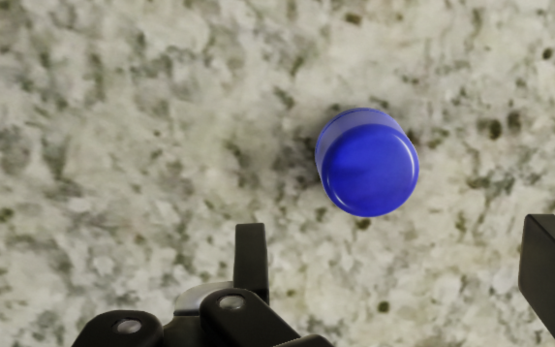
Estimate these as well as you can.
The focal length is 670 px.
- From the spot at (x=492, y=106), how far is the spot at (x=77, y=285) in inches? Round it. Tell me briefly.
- Looks like 6 inches.
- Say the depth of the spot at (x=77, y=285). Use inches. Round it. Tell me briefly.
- Looks like 9 inches.
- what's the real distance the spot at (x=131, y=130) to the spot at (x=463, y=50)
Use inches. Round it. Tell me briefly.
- Somewhere around 4 inches.
